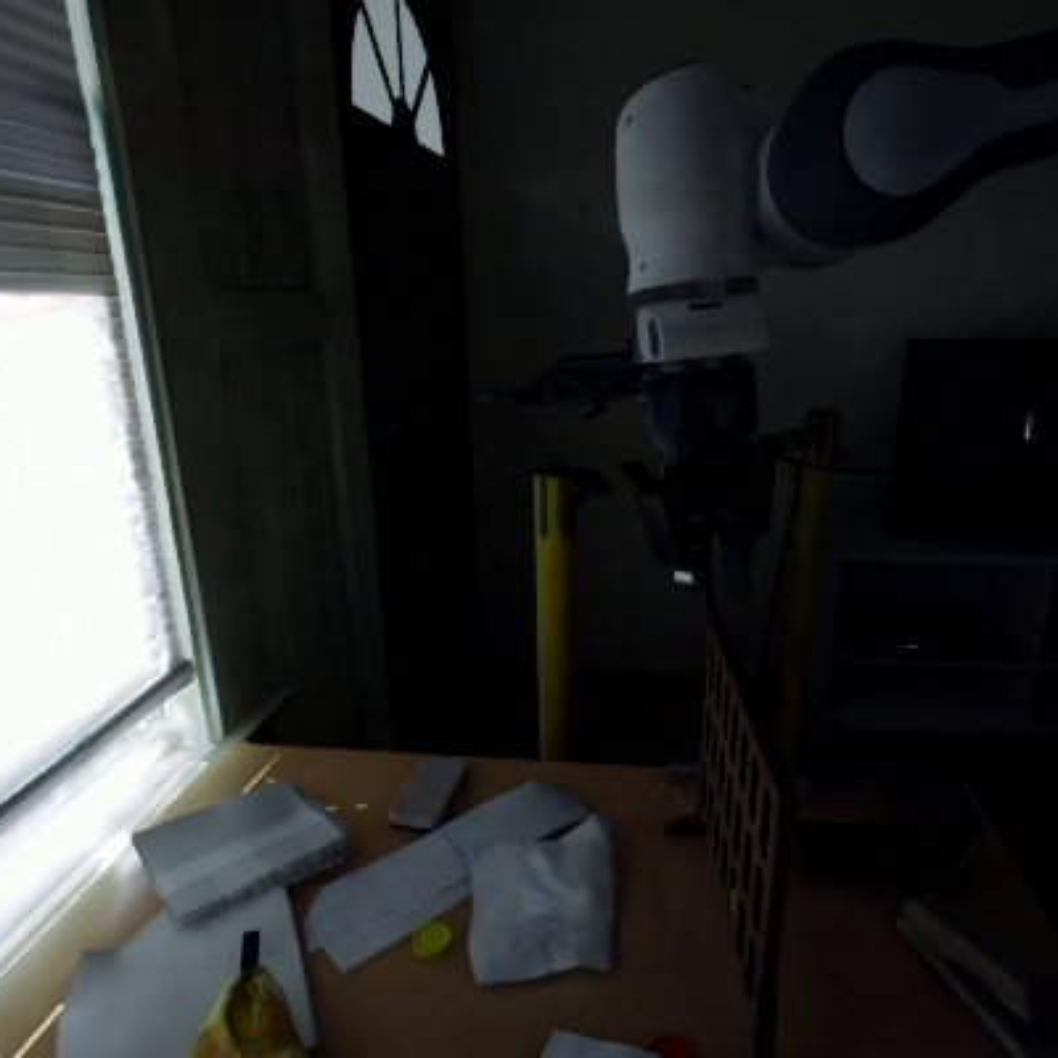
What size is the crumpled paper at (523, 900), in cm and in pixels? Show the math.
Actual size ≈ 12.8 cm
Edge pixels: (474, 906), (613, 892)
Size in pixels = √((613 - 474)² + (906 - 892)²) = 140 px
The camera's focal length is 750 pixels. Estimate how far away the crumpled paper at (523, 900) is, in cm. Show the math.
Depth = focal length · actual size / size in pixels = 750 · 12.8 / 140 = 68.6 cm
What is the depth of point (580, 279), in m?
2.212
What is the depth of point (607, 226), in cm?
216.1
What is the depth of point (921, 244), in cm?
209.9
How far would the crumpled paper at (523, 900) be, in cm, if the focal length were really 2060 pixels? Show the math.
Depth = focal length · actual size / size in pixels = 2060 · 12.8 / 140 = 188.3 cm
